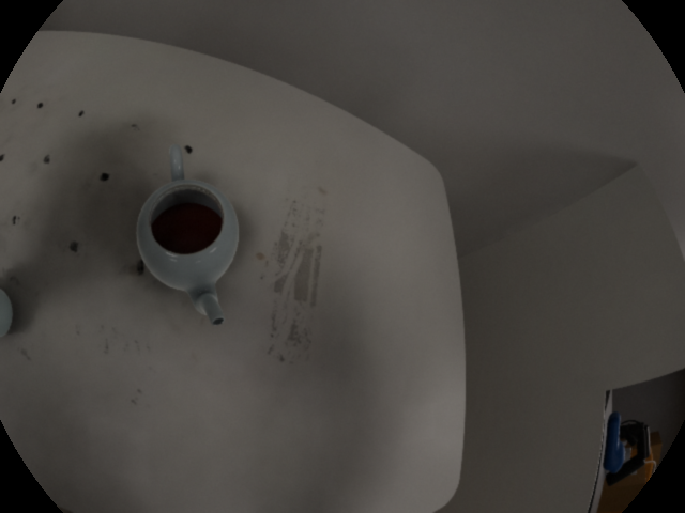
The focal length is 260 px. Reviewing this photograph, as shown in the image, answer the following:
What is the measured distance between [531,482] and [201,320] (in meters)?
0.876

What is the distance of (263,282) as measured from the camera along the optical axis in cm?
22.4

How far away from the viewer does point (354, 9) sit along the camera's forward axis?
0.829 feet

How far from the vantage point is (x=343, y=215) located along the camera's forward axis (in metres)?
0.301

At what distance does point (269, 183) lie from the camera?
10.33 inches

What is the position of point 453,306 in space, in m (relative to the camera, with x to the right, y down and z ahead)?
(0.162, 0.073, 0.355)

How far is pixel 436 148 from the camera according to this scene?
48.9cm

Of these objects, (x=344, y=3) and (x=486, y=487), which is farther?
(x=486, y=487)

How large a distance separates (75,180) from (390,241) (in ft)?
1.197

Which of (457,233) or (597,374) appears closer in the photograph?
(597,374)

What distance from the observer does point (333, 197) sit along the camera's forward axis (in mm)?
303

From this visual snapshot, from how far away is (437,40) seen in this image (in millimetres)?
282

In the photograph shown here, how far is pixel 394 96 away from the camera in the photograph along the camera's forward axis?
39.2 cm

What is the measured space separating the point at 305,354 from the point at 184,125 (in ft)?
0.894

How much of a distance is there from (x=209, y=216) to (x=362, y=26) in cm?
34.9

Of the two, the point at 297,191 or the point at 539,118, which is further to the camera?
the point at 539,118

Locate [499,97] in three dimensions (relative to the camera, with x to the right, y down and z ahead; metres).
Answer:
(0.283, -0.287, 0.351)
